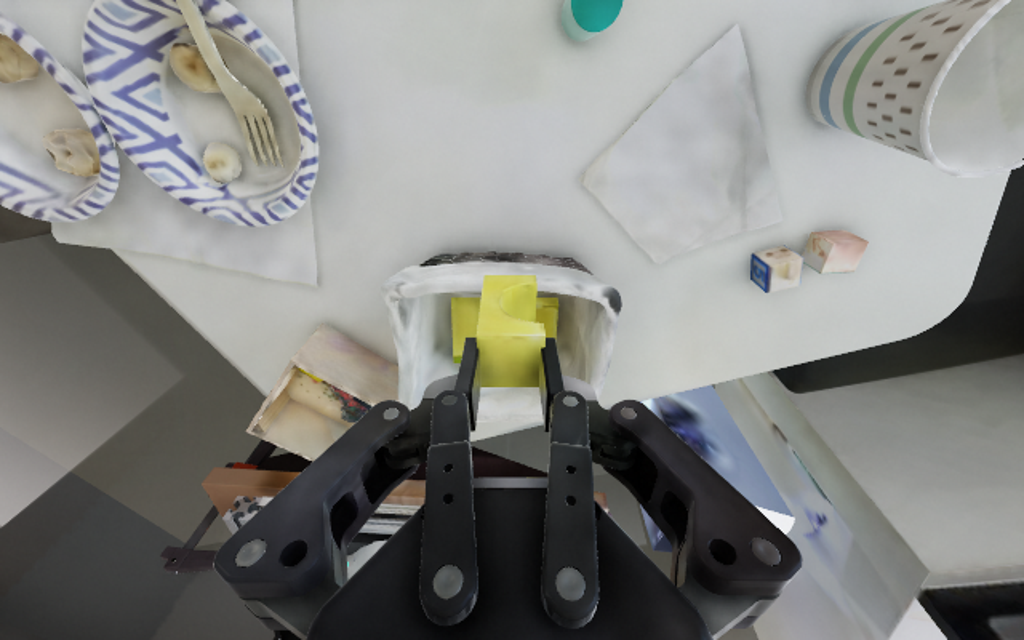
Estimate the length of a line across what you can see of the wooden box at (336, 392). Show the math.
Physical span ≈ 14.8 cm
Opposite edges: (298, 454), (365, 347)
Span in pixels = sqrt((365 - 298)^2 + (454 - 347)^2) = 126 px
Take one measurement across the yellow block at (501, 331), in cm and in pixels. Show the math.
Physical span ≈ 2.9 cm
Opposite edges: (476, 331), (543, 331)
Span in pixels = 543 - 476 = 67 px
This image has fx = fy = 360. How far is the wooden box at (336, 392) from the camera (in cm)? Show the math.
Distance = focal length * physical span / span in pixels = 360 * 14.8 / 126 = 42.3 cm
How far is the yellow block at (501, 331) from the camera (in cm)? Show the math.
Distance = focal length * physical span / span in pixels = 360 * 2.9 / 67 = 15.6 cm
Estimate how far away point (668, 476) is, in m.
0.104
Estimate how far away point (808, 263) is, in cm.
33.0
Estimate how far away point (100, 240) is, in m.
0.339
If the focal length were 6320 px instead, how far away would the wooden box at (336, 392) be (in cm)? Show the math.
Distance = focal length * physical span / span in pixels = 6320 * 14.8 / 126 = 742.3 cm
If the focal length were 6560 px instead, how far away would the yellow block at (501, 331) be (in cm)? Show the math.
Distance = focal length * physical span / span in pixels = 6560 * 2.9 / 67 = 283.9 cm
